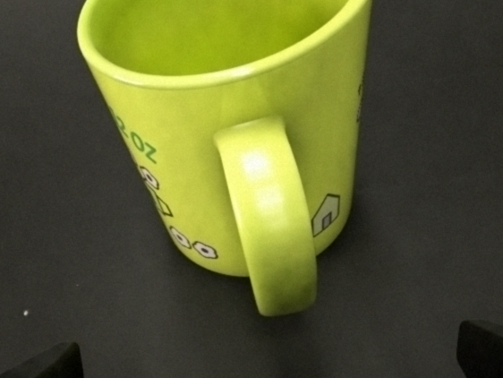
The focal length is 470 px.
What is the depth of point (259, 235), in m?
0.111
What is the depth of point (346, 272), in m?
0.182
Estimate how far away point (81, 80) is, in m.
0.295
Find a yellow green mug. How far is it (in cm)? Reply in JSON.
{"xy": [280, 0], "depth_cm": 17.0}
